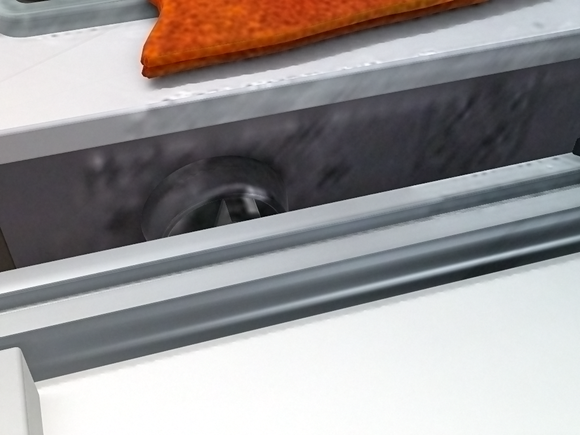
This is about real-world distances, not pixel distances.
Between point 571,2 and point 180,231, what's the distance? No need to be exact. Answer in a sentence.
I get 15 centimetres.
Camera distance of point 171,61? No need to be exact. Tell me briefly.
Around 23 centimetres.
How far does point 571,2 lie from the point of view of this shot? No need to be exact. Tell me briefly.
Maybe 27 centimetres.
